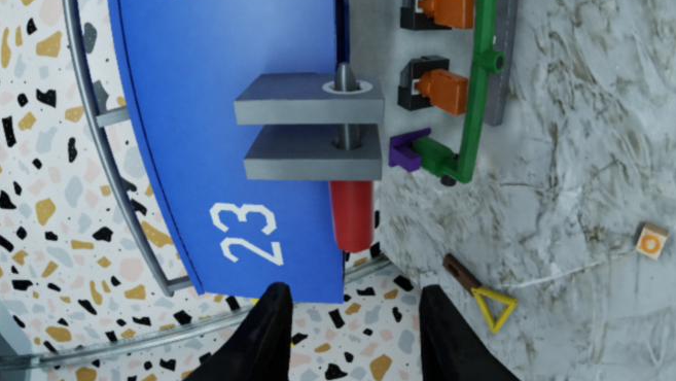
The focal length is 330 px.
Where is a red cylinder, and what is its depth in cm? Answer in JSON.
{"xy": [354, 216], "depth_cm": 11.9}
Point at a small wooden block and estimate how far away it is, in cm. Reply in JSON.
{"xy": [650, 240], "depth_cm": 20.8}
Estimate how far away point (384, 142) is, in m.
0.296
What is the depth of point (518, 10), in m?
0.314
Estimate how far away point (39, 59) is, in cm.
34.7
